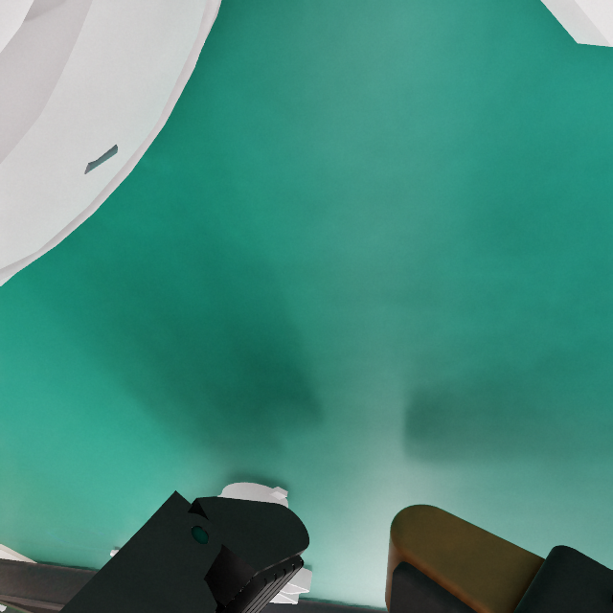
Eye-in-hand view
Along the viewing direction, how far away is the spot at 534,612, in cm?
8.5 cm
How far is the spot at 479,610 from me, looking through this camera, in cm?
9.2 cm
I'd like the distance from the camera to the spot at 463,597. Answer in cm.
9.4 cm
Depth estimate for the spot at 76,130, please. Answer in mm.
18 mm
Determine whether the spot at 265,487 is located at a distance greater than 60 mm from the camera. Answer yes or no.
Yes
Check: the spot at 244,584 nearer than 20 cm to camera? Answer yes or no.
Yes
